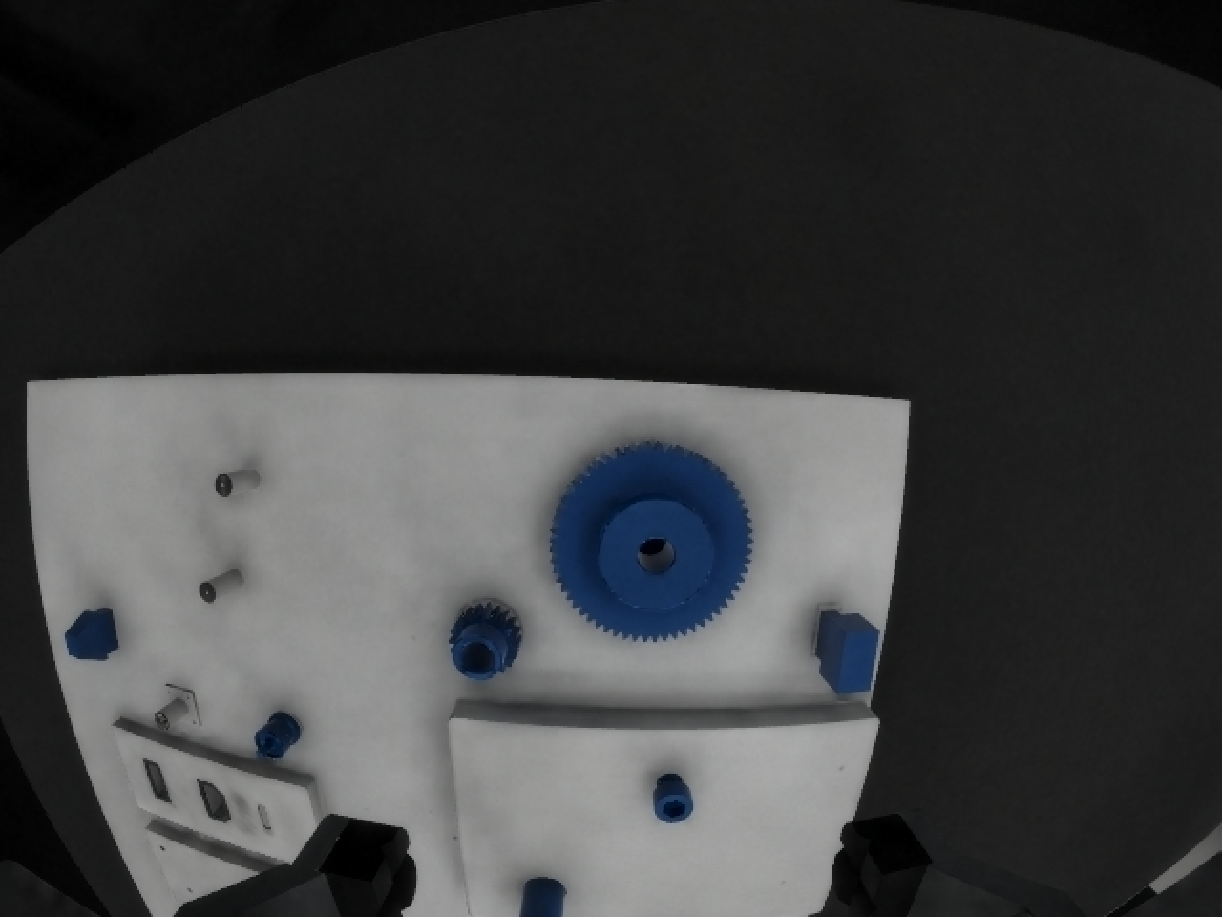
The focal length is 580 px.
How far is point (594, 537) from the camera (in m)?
0.17
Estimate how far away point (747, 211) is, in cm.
18.2
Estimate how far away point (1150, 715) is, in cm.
20.5
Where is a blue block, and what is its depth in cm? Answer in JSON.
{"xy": [90, 637], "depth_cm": 16.5}
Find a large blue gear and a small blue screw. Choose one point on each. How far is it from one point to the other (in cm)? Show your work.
Large blue gear: at (663, 595), depth: about 16.3 cm
Small blue screw: at (674, 791), depth: about 16.2 cm
Gap in the image plane: about 6.7 cm
Depth gap = 16.3 - 16.2 = 0.1 cm
Total distance = sqrt(gap in the image plane^2 + depth gap^2) = sqrt(6.7^2 + 0.1^2) = 6.7 cm
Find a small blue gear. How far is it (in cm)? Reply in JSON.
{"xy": [499, 631], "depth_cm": 17.3}
